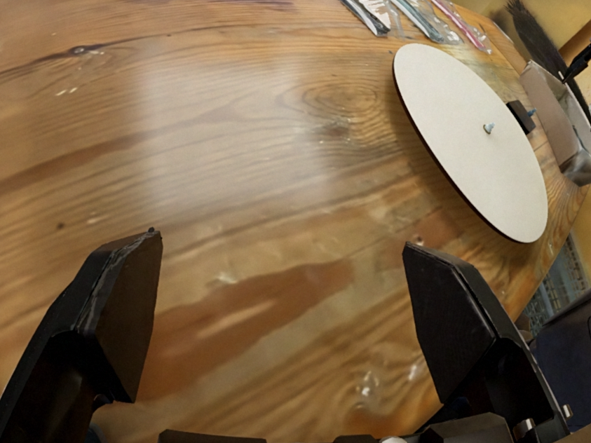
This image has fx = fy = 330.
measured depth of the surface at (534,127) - 36.4 cm.
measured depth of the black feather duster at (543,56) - 53.6 cm.
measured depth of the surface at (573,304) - 22.6 cm.
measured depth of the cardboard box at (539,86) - 42.2 cm.
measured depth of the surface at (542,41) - 52.2 cm.
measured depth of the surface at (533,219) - 24.2 cm.
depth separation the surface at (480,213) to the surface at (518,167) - 5.8 cm.
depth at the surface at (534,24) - 52.1 cm.
